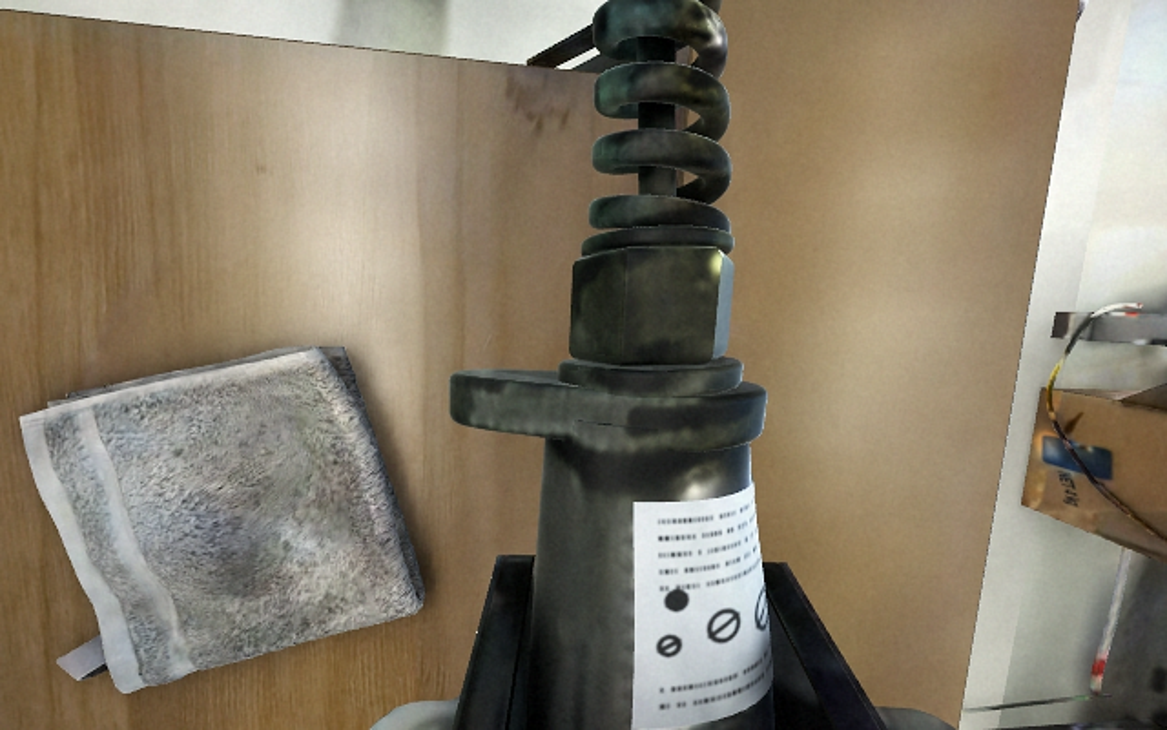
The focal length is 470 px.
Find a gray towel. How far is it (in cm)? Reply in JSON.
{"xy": [203, 479], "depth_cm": 25.9}
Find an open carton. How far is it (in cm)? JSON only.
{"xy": [1089, 418], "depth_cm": 105.6}
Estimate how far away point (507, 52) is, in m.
0.91
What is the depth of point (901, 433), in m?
0.18
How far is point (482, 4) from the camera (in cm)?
89.7
